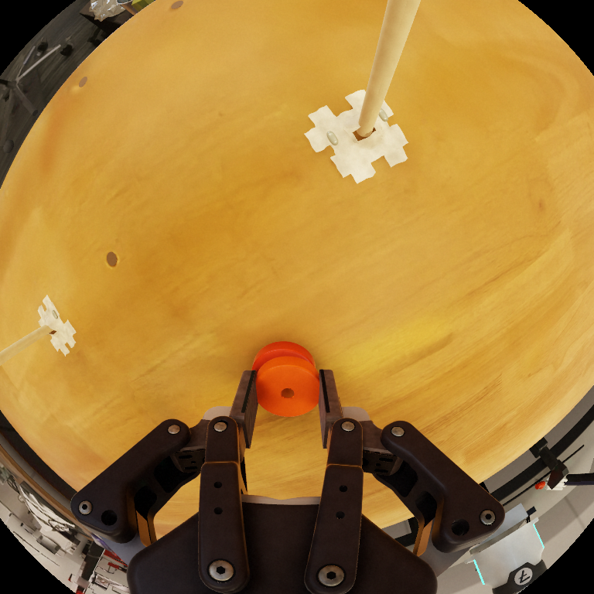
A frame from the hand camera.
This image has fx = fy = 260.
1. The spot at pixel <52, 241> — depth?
approx. 11.9 centimeters
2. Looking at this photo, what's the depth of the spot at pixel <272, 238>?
approx. 12.2 centimeters
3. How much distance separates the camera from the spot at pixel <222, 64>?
approx. 9.0 centimeters
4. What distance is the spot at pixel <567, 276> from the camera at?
approx. 12.6 centimeters
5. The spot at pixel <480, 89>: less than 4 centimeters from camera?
no
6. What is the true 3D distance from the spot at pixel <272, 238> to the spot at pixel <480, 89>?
approx. 16.1 centimeters
